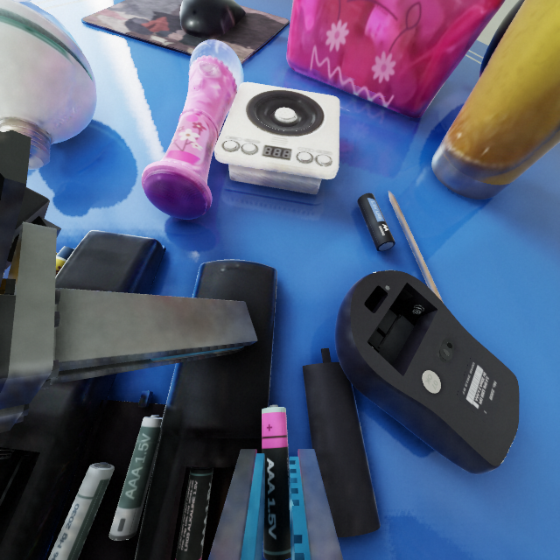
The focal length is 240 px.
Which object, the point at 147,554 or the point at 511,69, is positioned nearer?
the point at 147,554

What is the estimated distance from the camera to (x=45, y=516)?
100 millimetres

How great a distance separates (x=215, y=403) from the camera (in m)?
0.117

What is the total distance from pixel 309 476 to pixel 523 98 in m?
0.254

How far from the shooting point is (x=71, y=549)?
0.097 m

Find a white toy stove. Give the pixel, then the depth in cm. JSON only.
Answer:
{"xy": [283, 146], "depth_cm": 19.7}

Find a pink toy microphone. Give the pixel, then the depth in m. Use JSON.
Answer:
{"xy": [218, 89], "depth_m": 0.209}

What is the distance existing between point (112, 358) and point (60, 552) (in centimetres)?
9.2

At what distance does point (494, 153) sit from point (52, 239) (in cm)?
27.5

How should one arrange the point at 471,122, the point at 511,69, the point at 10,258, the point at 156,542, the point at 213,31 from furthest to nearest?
the point at 213,31
the point at 471,122
the point at 511,69
the point at 156,542
the point at 10,258

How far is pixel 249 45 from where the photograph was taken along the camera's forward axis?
0.327m

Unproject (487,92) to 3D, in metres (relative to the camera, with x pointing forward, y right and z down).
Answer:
(0.180, 0.153, -0.138)

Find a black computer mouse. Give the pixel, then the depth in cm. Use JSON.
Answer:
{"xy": [385, 311], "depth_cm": 12.4}

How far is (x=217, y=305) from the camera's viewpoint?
116 mm

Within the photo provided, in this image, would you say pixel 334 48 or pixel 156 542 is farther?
pixel 334 48

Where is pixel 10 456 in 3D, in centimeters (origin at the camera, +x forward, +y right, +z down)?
(11.0, -12.0, 7.9)

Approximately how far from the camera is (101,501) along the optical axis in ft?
0.354

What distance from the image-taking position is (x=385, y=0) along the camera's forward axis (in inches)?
9.02

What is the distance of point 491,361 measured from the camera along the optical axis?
127 millimetres

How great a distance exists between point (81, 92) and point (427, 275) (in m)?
0.296
